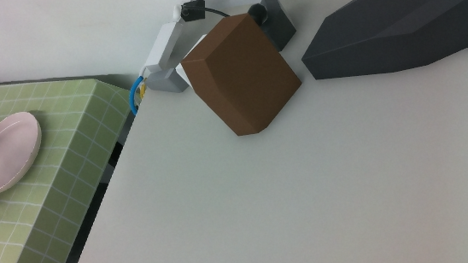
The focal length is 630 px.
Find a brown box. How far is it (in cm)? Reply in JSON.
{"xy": [248, 93], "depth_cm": 76.2}
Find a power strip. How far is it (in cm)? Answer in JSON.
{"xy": [160, 80], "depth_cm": 92.4}
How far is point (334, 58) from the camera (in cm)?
74.7
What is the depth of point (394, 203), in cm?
65.5
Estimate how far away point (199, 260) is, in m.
0.76
